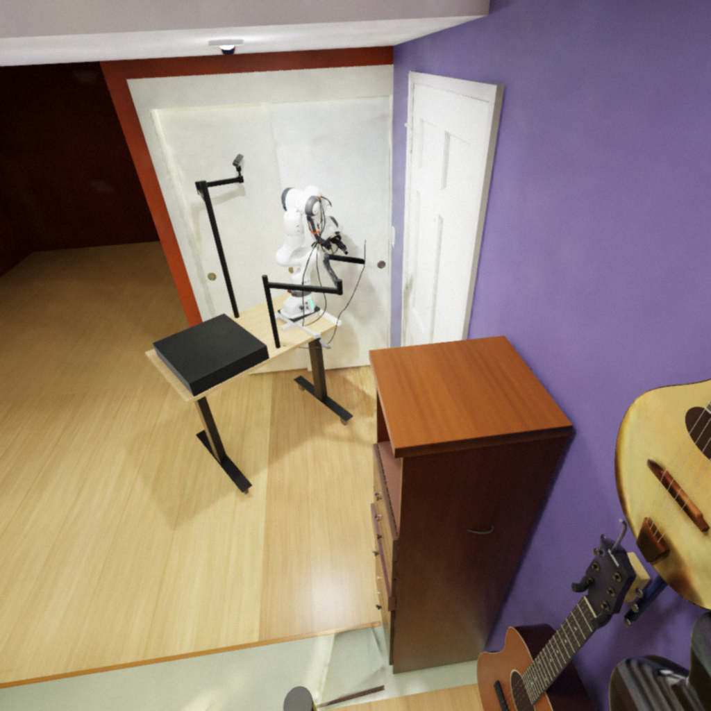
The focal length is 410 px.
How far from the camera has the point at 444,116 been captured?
1.541 metres

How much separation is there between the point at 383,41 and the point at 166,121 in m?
1.299

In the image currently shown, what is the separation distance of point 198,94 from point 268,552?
8.245 ft

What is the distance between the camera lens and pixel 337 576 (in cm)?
211.5

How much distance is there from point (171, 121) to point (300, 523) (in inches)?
95.50

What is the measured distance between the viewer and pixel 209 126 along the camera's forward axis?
7.762 feet

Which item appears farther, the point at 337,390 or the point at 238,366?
the point at 337,390

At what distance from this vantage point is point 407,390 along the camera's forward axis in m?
1.031

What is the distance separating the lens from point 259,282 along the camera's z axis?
298.3 cm

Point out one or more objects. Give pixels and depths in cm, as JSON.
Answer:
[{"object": "wooden cabinet", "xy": [426, 385], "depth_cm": 104.5}]

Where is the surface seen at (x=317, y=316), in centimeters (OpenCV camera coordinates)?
(-23.8, -24.3, 256.8)

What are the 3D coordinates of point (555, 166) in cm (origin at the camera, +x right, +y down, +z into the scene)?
(44.3, -41.7, 90.1)

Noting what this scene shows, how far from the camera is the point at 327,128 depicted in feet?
7.879

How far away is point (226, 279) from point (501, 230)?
1720mm

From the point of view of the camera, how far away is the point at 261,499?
8.197 feet

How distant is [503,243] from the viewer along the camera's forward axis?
118.5cm

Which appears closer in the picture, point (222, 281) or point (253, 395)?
point (222, 281)

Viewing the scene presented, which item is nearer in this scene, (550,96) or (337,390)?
(550,96)
